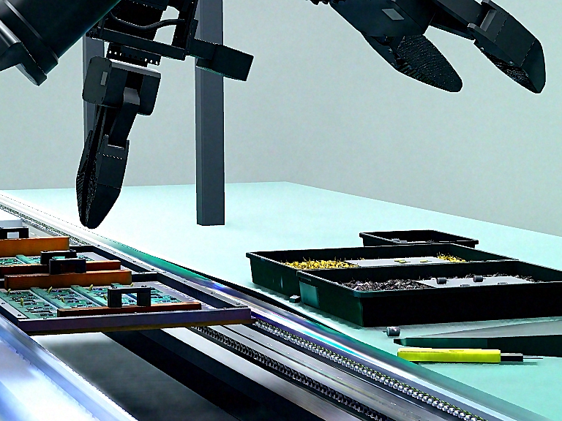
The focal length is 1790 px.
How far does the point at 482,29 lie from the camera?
4.278 ft

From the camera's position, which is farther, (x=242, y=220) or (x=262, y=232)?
(x=242, y=220)

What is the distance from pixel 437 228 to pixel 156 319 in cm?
94.0

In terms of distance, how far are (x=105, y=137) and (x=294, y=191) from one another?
147.6cm

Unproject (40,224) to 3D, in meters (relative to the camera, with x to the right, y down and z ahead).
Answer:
(-0.370, 0.022, 2.747)

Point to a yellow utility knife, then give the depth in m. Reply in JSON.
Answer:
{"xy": [427, 353], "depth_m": 1.456}

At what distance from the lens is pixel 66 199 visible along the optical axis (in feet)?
10.304

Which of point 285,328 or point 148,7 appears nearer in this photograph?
point 285,328

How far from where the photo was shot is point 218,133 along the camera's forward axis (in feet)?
8.629

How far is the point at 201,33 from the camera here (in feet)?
8.566

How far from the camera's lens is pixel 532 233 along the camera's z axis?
2.496 metres

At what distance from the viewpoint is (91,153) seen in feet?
6.063

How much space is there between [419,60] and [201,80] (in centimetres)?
121.6

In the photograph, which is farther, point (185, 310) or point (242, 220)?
point (242, 220)

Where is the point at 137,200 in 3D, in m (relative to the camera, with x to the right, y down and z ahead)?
(-0.248, -0.017, 3.099)

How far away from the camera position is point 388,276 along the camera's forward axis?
182.7cm

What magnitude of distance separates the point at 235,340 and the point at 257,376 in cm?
7.5

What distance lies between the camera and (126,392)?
6.289ft
